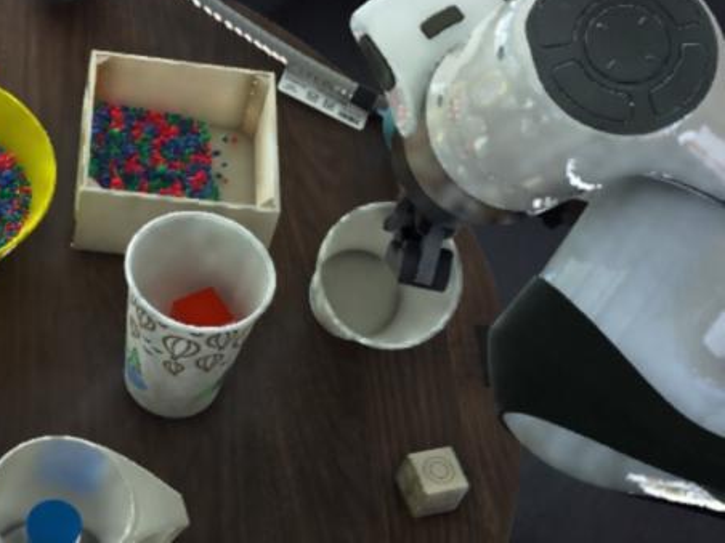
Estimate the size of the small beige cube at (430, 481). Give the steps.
True span ≈ 4.3 cm
Opposite edges: (399, 488), (464, 474)
Span in pixels = √((464 - 399)² + (488 - 474)²) = 66 px
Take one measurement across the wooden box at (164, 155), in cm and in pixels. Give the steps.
True span ≈ 13.4 cm
Opposite edges: (80, 149), (278, 165)
Span in pixels = √((278 - 80)² + (165 - 149)²) = 199 px
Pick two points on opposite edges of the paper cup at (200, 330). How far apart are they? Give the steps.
True span ≈ 12.9 cm
Opposite edges: (200, 211), (200, 411)
Span in pixels = 411 - 211 = 200 px
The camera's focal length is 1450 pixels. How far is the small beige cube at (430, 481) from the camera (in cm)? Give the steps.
Depth = focal length × true span / span in pixels = 1450 × 4.3 / 66 = 94.5 cm
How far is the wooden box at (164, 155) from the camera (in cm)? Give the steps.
Depth = focal length × true span / span in pixels = 1450 × 13.4 / 199 = 97.6 cm
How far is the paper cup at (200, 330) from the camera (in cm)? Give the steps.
Depth = focal length × true span / span in pixels = 1450 × 12.9 / 200 = 93.5 cm
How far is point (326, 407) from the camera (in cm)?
93.8
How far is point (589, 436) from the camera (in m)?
0.56
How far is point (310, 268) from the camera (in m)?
1.01
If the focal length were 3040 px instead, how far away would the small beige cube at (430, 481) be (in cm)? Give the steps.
Depth = focal length × true span / span in pixels = 3040 × 4.3 / 66 = 198.1 cm
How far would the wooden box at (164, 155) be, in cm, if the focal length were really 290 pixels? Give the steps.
Depth = focal length × true span / span in pixels = 290 × 13.4 / 199 = 19.5 cm
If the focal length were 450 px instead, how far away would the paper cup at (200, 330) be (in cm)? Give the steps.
Depth = focal length × true span / span in pixels = 450 × 12.9 / 200 = 29.0 cm
